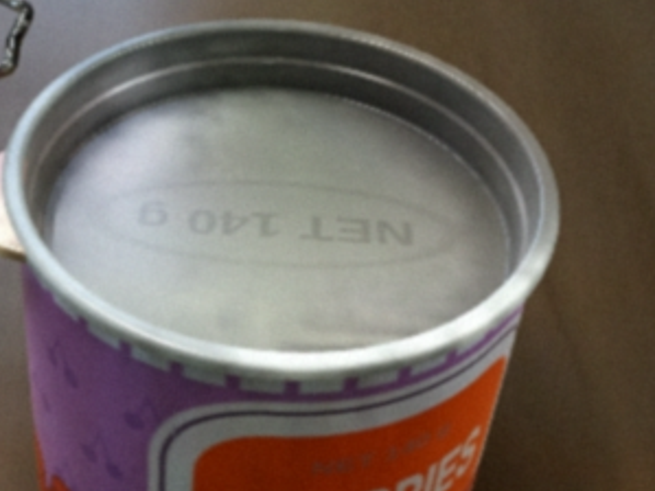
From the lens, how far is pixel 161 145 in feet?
0.589

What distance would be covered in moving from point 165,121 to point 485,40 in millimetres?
126

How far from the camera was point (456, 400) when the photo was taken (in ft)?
0.515

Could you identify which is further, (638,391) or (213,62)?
(638,391)

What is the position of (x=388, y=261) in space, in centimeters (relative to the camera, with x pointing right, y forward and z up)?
(0.7, 16.6, -0.2)

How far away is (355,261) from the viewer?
16.6 cm

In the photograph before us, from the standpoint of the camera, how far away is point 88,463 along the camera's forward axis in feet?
0.537

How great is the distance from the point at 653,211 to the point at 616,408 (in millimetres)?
52

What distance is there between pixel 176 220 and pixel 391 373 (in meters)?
0.038

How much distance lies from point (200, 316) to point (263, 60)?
0.048 meters

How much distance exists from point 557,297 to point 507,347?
74mm

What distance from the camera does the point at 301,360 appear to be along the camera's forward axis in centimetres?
14.0

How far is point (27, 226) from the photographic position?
0.151 m

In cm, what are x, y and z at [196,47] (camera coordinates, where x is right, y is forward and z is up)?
(-1.8, 18.6, 2.7)

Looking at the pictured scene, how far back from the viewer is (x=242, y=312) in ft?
0.516

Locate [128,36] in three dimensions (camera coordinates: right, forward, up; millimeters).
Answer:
(-42, 283, 44)

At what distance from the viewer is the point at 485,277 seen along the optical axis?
0.166 metres

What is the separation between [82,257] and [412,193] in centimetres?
4.4

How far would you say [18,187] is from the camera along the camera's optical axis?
156 mm
